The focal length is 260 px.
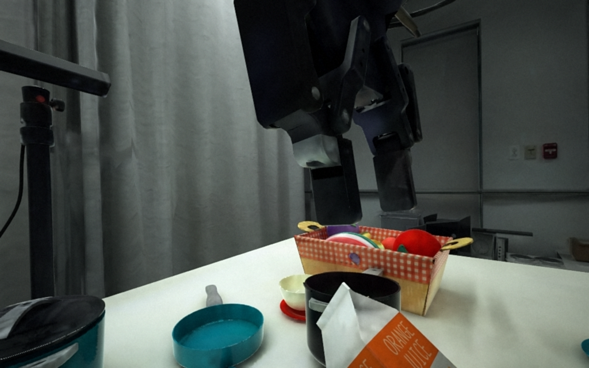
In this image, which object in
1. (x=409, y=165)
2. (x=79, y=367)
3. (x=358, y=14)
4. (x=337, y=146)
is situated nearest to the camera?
(x=337, y=146)

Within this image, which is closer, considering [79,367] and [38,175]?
[79,367]

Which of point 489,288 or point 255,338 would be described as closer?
point 255,338

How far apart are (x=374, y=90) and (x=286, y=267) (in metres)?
0.556

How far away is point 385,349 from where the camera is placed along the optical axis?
4.89 inches

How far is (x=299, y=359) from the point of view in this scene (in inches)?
11.95

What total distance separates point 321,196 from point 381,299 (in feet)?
0.645

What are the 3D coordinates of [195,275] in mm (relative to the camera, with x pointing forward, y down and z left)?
(585, 208, 227)

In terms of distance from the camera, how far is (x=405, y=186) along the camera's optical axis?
0.160 m

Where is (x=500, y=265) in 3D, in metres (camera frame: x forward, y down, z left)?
(0.635, 0.202, -0.509)

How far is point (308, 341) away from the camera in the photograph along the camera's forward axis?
0.296m

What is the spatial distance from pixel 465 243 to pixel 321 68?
0.398 m

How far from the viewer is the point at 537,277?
55.4cm

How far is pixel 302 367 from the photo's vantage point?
11.47 inches

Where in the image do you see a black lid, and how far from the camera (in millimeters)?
(58,325), 215 millimeters

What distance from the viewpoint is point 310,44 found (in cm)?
12.9

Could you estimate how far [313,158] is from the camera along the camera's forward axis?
0.107 meters

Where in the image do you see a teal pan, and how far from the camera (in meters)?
(193,337), 0.345 meters
